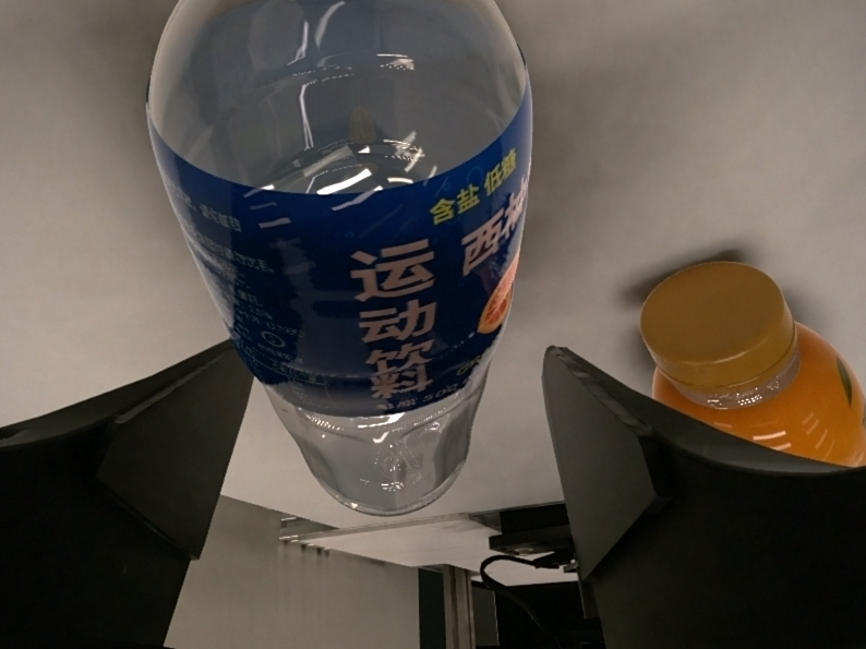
<question>gap between jaw tips and pixel (518, 511)?</question>
<answer>388 mm.</answer>
<question>In this wrist-cam shot, is pixel (690, 268) on the left or the right side of the fingers?</question>
<answer>Right.</answer>
<question>How much more must the gripper move forward for its fingers to be level with pixel (690, 268)?</question>
<answer>36 mm.</answer>
<question>Give the straight-line distance between pixel (841, 369) and the tool tip.</question>
<answer>141 mm.</answer>
